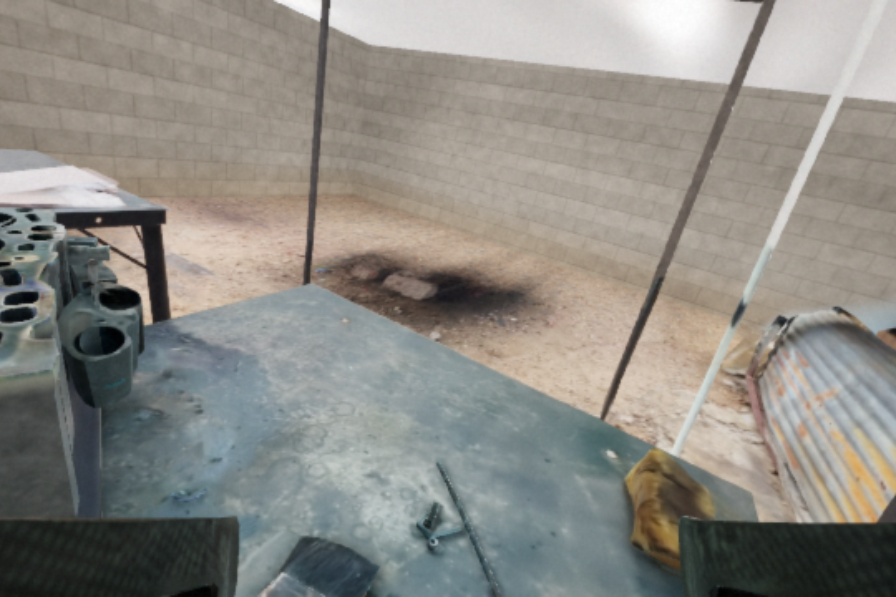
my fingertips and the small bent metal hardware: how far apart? approximately 43.1 cm
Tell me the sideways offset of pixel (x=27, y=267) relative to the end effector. 34.2 cm left
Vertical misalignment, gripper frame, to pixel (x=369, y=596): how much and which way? 19.8 cm down
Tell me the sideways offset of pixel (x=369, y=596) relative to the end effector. 6.0 cm left
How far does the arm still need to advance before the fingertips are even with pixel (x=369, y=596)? approximately 34.3 cm
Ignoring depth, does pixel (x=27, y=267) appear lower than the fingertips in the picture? no
